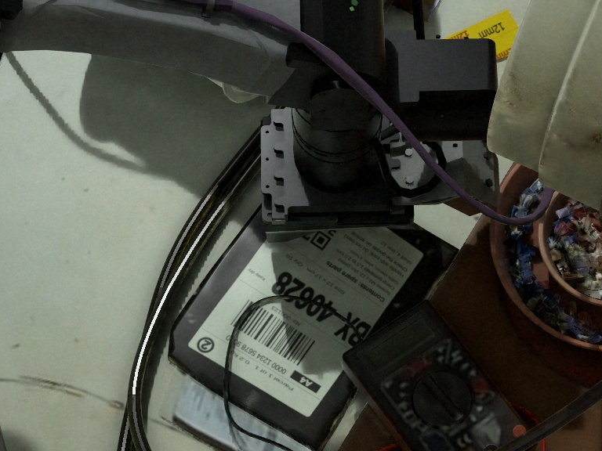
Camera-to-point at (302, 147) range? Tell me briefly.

The camera is 146 cm from the point at (302, 147).

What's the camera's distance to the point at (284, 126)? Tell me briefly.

It's about 152 cm away.

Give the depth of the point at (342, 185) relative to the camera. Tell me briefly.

149 cm or so.

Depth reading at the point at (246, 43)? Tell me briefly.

Close to 132 cm.

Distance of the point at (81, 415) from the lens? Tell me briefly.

157 cm or so.

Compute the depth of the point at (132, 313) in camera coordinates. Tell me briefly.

Approximately 160 cm.

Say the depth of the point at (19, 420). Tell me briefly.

About 157 cm from the camera.

